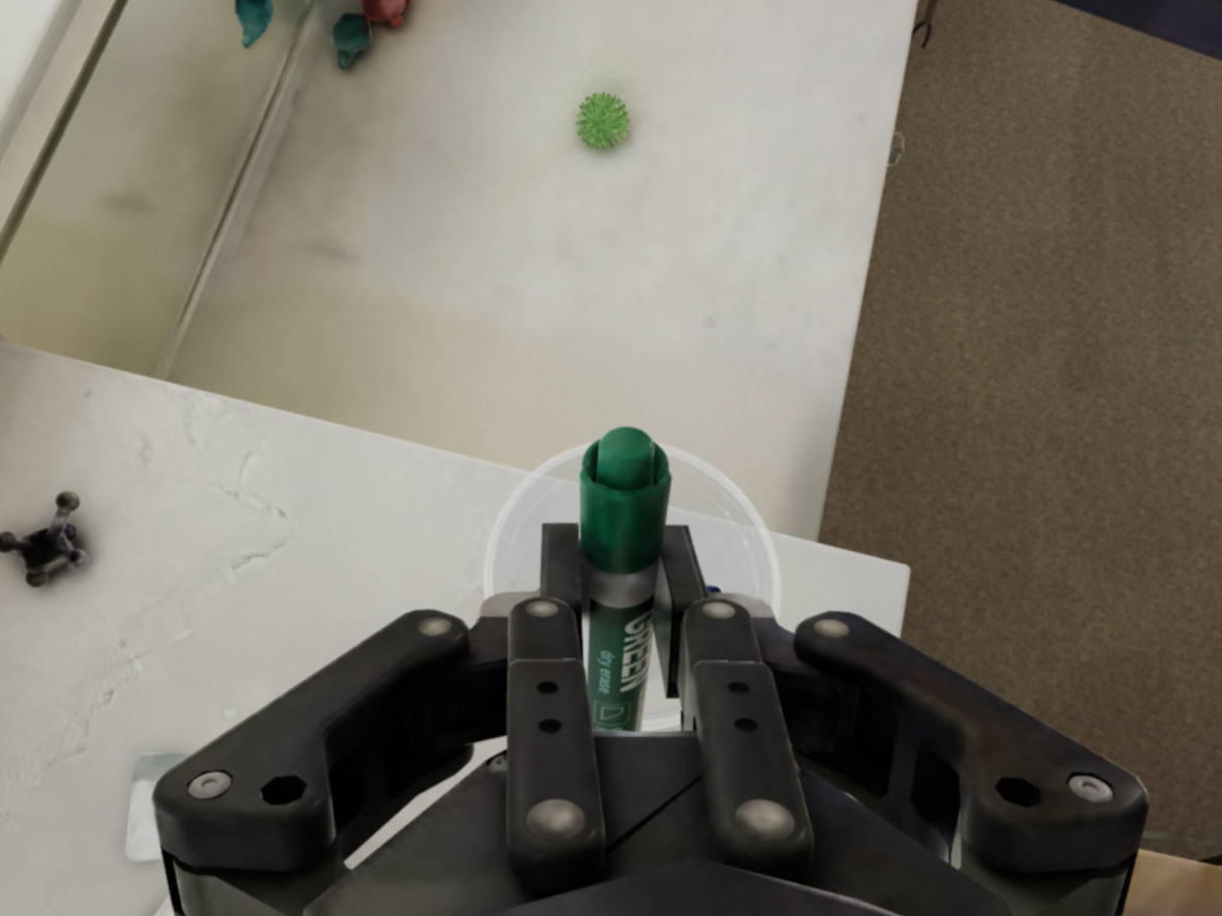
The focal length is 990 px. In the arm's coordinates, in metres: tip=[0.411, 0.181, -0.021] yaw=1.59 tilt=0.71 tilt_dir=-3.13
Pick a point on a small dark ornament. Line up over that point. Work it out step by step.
Small dark ornament: at (43, 553)
Spot straight below the gripper: (615, 567)
Offset right in the picture ≈ -0.228 m
Offset up in the picture ≈ 0.047 m
Picture right, in the arm's axes = (cos(yaw), sin(yaw)) = (cos(1.59), sin(1.59)) = (-0.019, 1.000)
Picture up, in the arm's axes = (-sin(yaw), cos(yaw)) = (-1.000, -0.019)
Move = offset right × picture right + offset up × picture up = -0.228 × (-0.019, 1.000) + 0.047 × (-1.000, -0.019) = (-0.043, -0.229) m
Goal = tip + move = (0.411, 0.181) + (-0.043, -0.229) = (0.368, -0.048) m
Length of the move = √((-0.043)² + (-0.229)²) = 0.233 m
Already lined up (within 0.02 m)? 0.233 ≥ 0.02, so no
